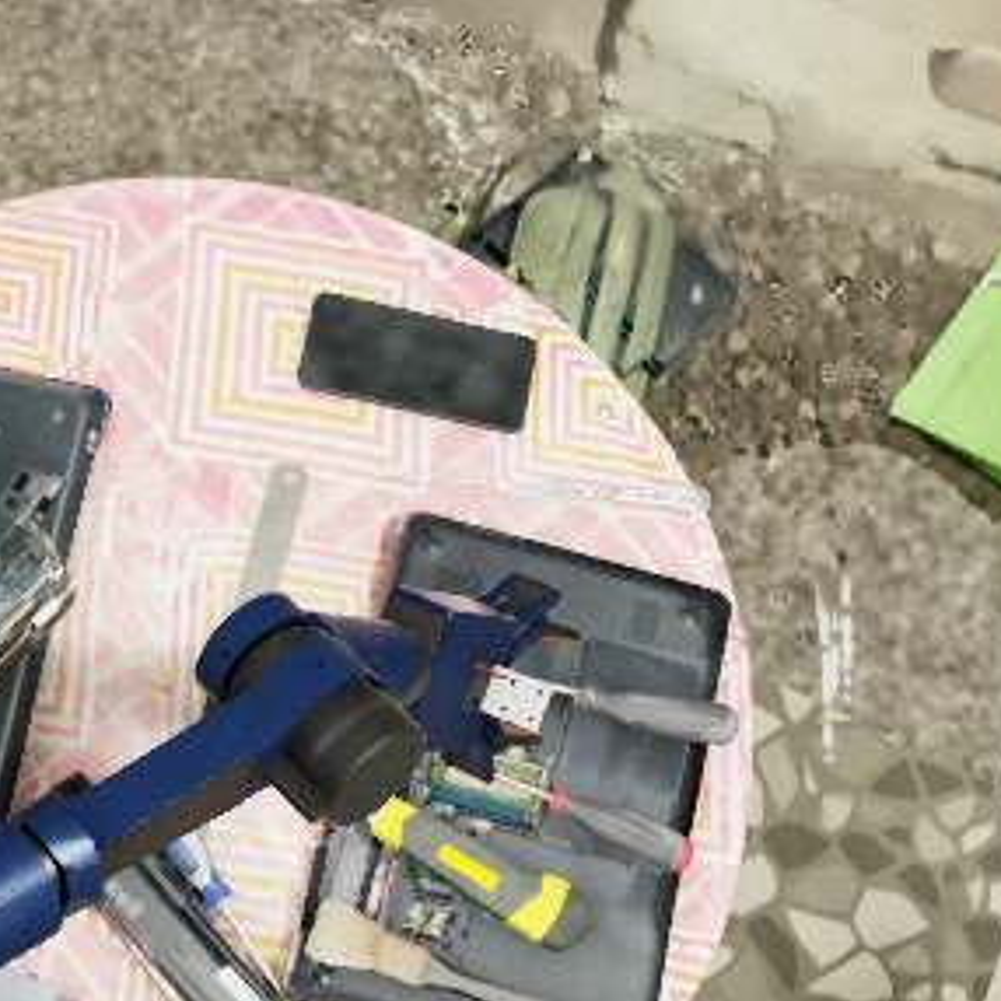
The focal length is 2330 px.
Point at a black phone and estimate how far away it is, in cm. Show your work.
Location: (477, 390)
Edges: (304, 338), (531, 387)
Apparent size = sqrt((531 - 304)^2 + (387 - 338)^2) = 232 px
Real size: about 16.0 cm
Distance = focal length * real size / apparent size = 2330 * 16.0 / 232 = 160.7 cm
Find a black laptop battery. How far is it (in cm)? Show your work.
Location: (138, 904)
Edges: (154, 985), (220, 933)
Apparent size = sqrt((220 - 154)^2 + (985 - 933)^2) = 84 px
Real size: about 5.2 cm
Distance = focal length * real size / apparent size = 2330 * 5.2 / 84 = 144.2 cm
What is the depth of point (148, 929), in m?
1.450
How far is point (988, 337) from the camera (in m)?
2.390
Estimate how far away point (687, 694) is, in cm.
151.2
